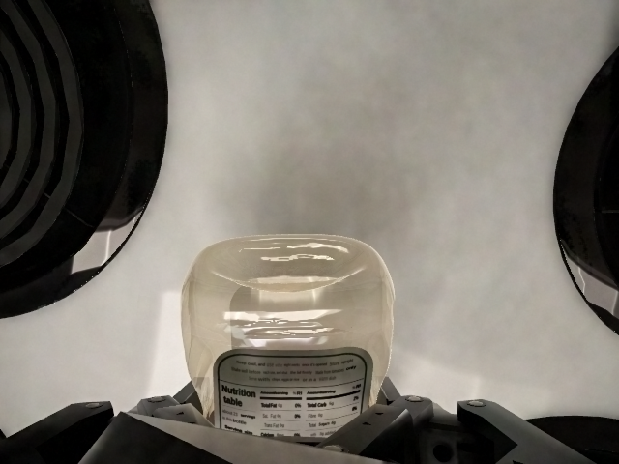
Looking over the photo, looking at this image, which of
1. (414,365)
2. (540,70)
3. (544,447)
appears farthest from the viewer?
(414,365)

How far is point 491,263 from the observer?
21.5 centimetres

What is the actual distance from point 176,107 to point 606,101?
0.201 m

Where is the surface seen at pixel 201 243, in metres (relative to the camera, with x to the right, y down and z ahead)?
(-0.057, 0.006, 0.226)

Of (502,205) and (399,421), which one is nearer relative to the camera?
(399,421)

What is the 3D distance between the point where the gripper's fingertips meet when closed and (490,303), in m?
0.110

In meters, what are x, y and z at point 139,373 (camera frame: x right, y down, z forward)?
(-0.097, 0.081, 0.244)

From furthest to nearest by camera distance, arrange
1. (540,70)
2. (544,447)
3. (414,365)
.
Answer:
(414,365) → (540,70) → (544,447)

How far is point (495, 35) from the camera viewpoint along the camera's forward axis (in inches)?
7.72

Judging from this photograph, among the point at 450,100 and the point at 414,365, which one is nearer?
the point at 450,100

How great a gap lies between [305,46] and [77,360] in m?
0.211

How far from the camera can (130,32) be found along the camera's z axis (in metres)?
0.205

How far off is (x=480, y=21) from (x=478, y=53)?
14mm

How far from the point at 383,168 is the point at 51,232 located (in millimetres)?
196

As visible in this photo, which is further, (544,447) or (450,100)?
(450,100)

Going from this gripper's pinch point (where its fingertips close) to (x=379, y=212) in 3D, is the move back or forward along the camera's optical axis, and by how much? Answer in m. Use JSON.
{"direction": "forward", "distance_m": 0.025}

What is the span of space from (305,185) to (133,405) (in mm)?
162

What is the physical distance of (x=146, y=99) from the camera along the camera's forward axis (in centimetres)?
21.0

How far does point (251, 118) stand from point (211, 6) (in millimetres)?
55

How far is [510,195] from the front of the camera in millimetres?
208

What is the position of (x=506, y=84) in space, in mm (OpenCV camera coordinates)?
(91, -69, 199)

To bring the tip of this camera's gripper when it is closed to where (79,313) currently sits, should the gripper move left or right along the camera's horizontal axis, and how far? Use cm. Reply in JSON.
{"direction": "left", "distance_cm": 12.0}

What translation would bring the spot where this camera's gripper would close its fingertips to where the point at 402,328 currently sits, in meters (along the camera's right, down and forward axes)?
(0.057, -0.022, 0.035)

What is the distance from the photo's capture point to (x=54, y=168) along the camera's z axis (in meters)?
0.257

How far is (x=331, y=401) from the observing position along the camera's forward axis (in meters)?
0.144

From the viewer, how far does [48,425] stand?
116 millimetres

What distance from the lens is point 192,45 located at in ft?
0.683
